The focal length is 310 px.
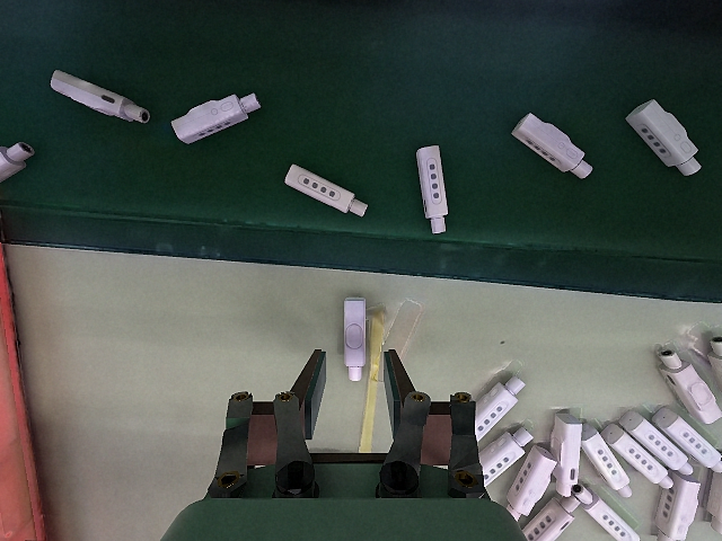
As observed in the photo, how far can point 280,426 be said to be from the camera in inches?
4.25

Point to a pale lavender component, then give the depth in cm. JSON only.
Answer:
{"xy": [354, 331], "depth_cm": 20.5}

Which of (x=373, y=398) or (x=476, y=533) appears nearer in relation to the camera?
(x=476, y=533)

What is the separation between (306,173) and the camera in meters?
0.202

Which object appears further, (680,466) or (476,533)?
(680,466)

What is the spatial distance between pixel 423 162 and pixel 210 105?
142 mm

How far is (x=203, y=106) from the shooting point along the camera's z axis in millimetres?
197

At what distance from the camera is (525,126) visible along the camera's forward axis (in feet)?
0.652

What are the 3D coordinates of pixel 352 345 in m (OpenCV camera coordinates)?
(-0.006, 0.050, 0.206)

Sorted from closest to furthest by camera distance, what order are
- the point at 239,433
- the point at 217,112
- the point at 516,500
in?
the point at 239,433
the point at 217,112
the point at 516,500

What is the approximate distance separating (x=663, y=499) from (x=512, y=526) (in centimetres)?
27.5

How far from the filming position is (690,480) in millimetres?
218

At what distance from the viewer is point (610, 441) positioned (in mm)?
217

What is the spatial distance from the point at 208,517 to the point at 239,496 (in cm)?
1.6

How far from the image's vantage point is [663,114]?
0.649 ft

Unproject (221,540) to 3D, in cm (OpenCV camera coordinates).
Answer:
(-2.8, 5.5, 6.3)

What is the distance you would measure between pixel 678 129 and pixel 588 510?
266 millimetres

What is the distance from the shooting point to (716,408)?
212 millimetres
